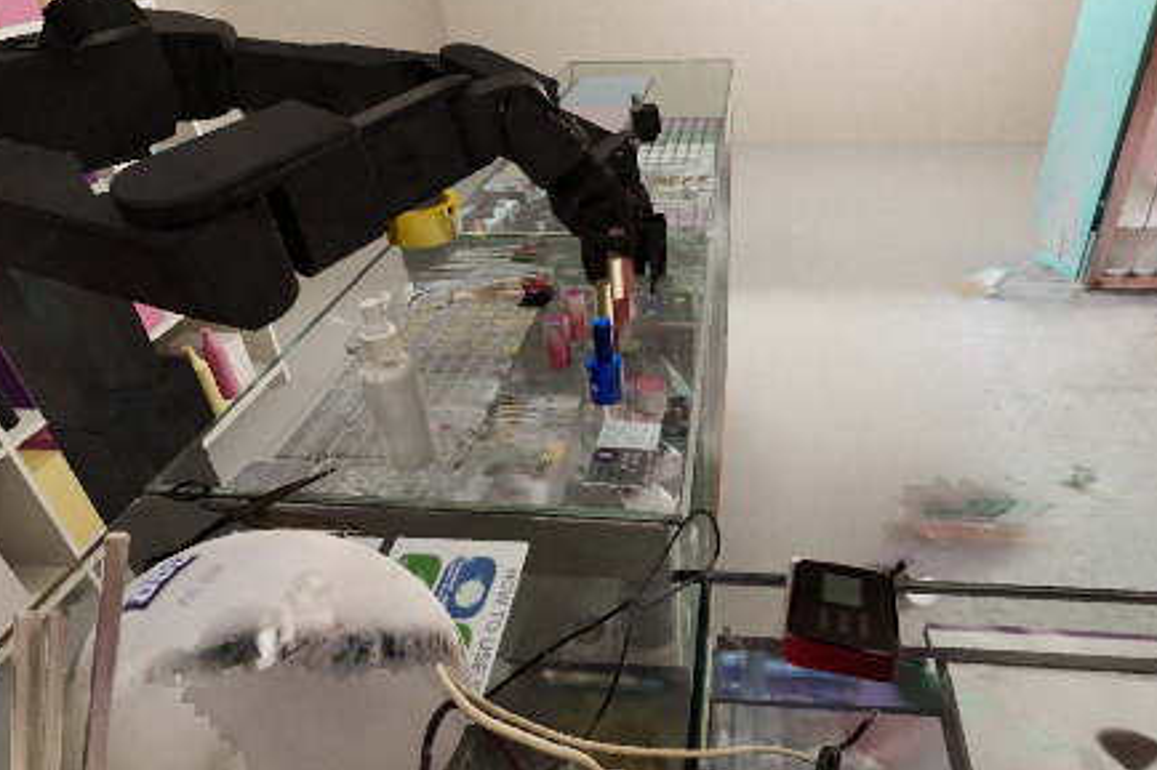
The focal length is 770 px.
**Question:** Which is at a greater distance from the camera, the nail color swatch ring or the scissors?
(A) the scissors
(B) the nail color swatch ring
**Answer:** B

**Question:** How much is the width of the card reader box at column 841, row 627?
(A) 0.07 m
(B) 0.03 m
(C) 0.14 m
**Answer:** A

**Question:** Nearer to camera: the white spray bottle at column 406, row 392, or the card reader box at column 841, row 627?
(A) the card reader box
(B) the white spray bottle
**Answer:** A

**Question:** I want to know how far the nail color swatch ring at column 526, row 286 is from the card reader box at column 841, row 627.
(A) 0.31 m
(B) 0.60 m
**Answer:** B

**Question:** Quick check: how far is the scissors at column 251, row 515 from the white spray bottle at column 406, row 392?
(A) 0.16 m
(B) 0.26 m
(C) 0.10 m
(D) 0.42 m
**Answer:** A

